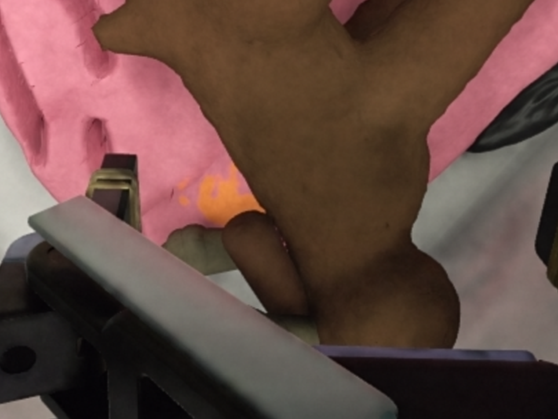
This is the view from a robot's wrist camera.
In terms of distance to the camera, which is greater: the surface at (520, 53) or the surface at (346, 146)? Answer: The surface at (520, 53)
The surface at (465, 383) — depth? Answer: 9.6 cm
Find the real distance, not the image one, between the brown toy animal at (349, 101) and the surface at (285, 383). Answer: 12.1 cm
